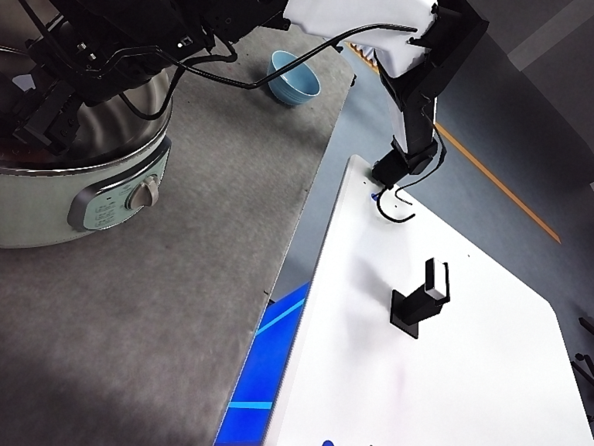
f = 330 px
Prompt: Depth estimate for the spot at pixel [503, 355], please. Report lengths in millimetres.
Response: about 665 mm

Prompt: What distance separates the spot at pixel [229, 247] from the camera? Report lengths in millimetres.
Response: about 446 mm

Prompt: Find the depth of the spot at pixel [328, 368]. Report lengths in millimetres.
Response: about 435 mm

